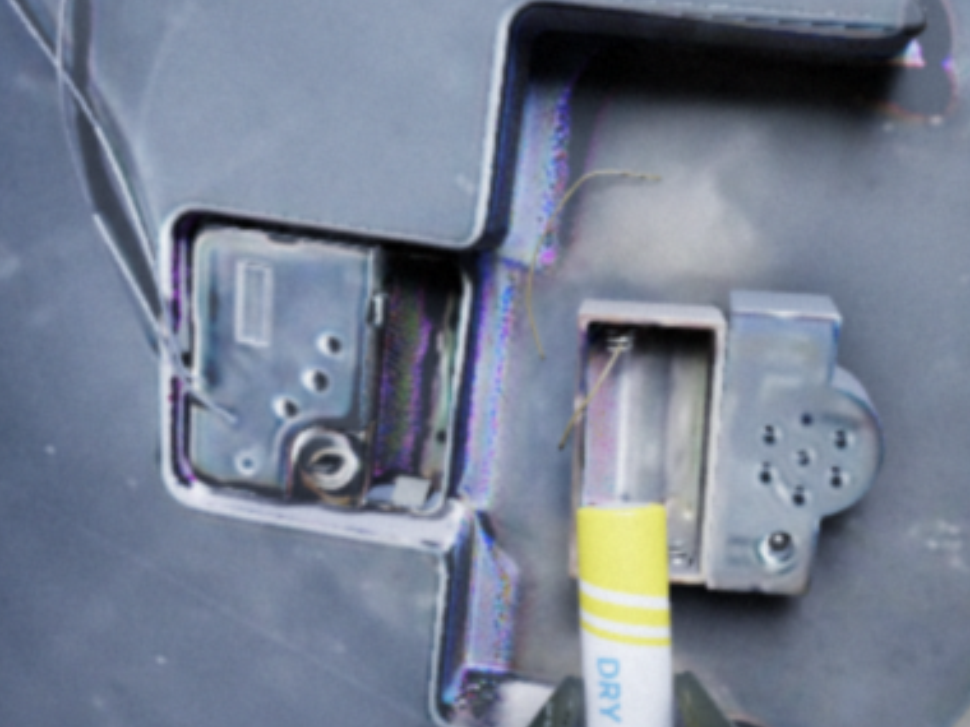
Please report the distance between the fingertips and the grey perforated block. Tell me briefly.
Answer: I'd put it at 0.058 meters.
